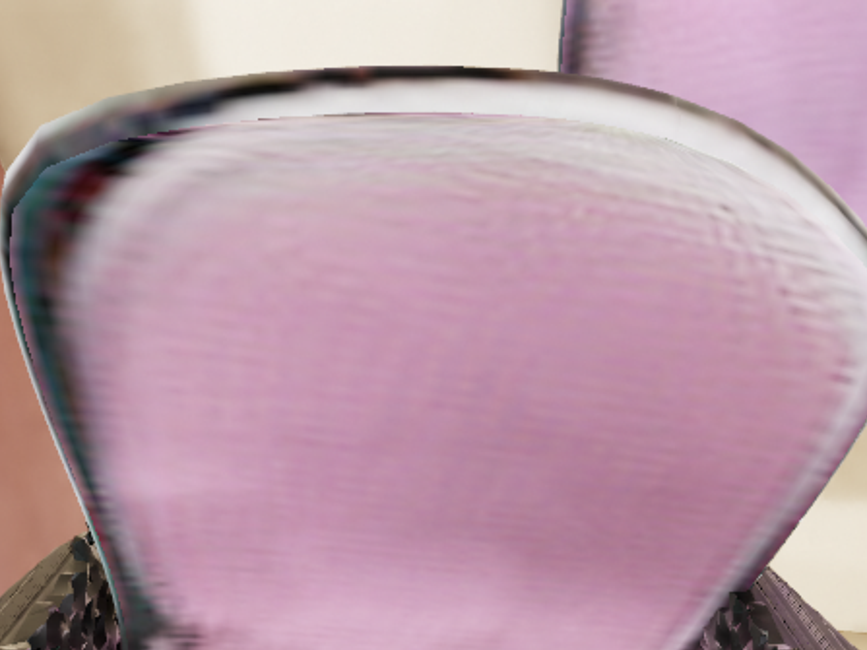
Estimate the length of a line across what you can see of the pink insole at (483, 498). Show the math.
Actual size: about 6.2 cm
Edge pixels: (77, 498), (818, 498)
Size in pixels = 818 - 77 = 741 px
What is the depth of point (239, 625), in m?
0.133
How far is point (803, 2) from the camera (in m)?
0.203
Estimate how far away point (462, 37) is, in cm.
22.1
